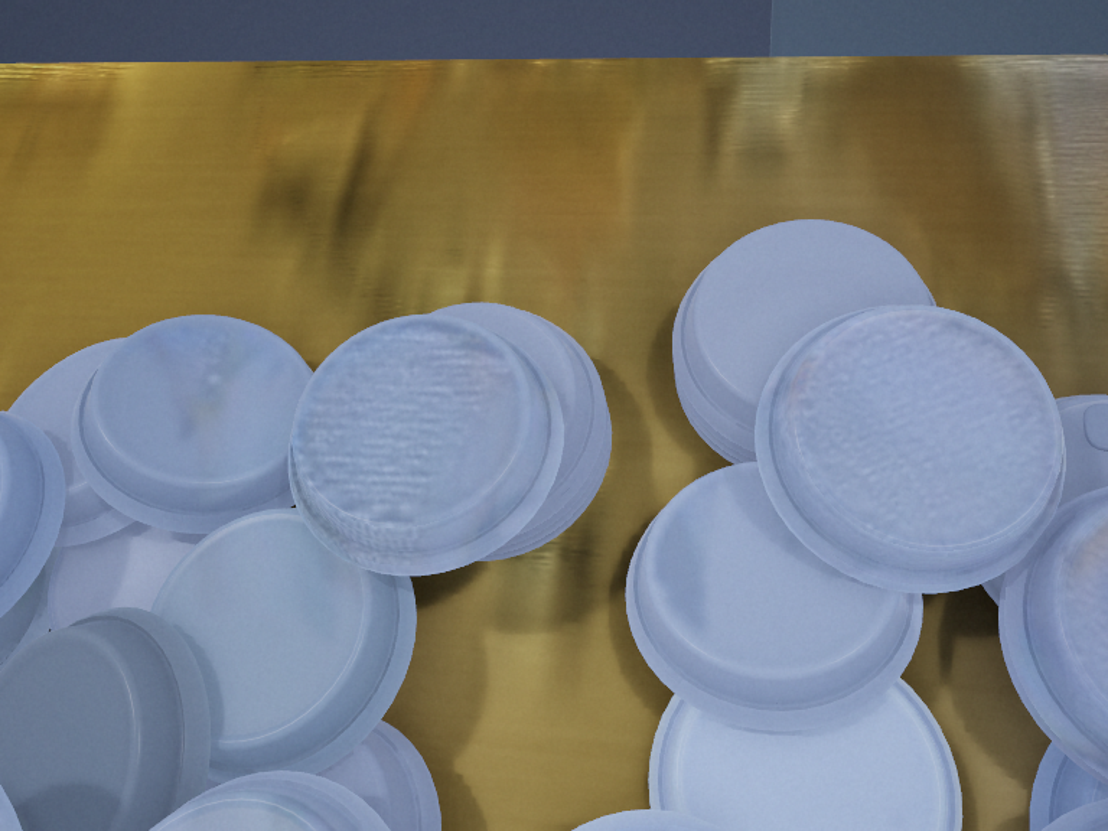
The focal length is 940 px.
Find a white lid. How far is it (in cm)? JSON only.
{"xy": [709, 644], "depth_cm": 25.2}
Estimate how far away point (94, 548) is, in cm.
31.2
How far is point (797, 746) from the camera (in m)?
0.253
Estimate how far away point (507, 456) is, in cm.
26.0
